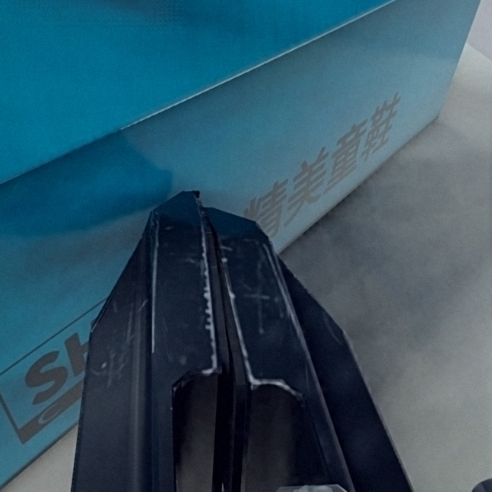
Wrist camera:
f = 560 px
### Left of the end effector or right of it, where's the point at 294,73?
The answer is right.

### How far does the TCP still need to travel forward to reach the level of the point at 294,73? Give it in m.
0.025 m from the fingertips.

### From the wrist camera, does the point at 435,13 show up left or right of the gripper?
Right, as far as I can tell.

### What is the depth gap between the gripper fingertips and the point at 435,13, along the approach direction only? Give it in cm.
Looks like 7.4 cm.

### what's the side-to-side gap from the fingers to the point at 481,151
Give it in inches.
Should be 4.2 in right.

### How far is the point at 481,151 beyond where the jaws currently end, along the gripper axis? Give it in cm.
8.6 cm more.

